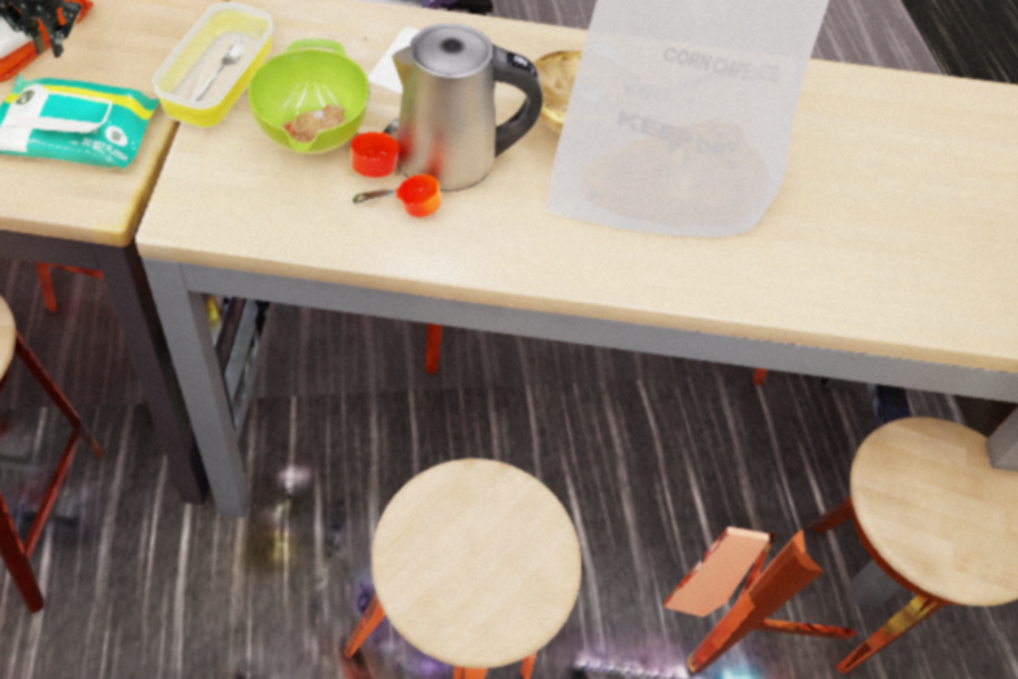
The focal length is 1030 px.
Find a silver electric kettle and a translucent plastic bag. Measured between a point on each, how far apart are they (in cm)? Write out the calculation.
Silver electric kettle: pixel (439, 62), depth ≈ 143.8 cm
Translucent plastic bag: pixel (692, 149), depth ≈ 145.5 cm
Gap across the image ≈ 37.6 cm
Depth gap = 145.5 - 143.8 = 1.7 cm
Distance = √(gap across the image² + depth gap²) = √(37.6² + 1.7²) = 37.6 cm
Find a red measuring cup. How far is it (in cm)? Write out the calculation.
Pixel: (367, 153)
Edges: (351, 145), (397, 147)
Size in pixels = √((397 - 351)² + (147 - 145)²) = 46 px
Real size ≈ 7.1 cm
Distance = focal length × real size / size in pixels = 1030 × 7.1 / 46 = 159.0 cm
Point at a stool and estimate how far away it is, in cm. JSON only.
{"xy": [487, 577], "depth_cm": 151.7}
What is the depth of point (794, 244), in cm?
155.7
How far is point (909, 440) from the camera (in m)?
1.712
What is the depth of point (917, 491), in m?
1.653
